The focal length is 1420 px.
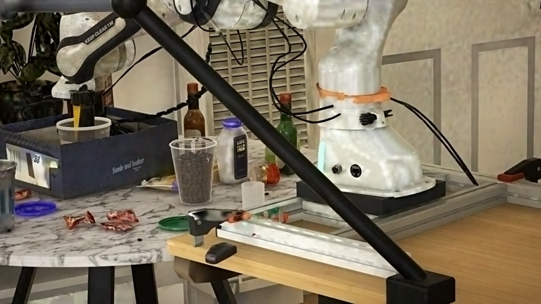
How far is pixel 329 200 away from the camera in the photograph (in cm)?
204.5

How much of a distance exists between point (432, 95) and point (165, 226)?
2.232m

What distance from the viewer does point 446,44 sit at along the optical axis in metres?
4.775

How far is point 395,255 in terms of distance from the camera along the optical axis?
2.061 metres

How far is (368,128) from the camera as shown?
8.081ft

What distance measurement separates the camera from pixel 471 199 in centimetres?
253.1

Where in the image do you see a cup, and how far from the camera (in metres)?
(187,175), 2.838 metres

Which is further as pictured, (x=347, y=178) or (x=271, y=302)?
(x=271, y=302)

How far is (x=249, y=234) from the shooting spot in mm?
2401

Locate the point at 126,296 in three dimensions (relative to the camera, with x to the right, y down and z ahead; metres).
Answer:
(-0.368, 0.371, 3.633)

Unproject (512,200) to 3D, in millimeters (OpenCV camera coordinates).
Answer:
(444, 89, 2605)

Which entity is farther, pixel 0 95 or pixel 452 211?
pixel 0 95

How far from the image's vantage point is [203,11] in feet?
8.589

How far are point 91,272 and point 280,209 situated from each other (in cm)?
58.9

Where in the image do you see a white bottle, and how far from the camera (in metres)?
(230,147), 3.002 metres

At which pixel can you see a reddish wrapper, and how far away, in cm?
(123, 215), 274.1 cm

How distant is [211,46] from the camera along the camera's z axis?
4.106 m

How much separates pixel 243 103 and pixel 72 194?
1004mm

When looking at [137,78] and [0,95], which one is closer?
[0,95]

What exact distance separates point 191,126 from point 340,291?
1117 mm

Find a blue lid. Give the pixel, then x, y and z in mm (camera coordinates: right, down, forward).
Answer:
[30, 208], at (-484, 114, 2857)

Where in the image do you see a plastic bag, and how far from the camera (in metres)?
[168,183], 2.964 metres

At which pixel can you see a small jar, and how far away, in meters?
(258,172), 2.977 meters
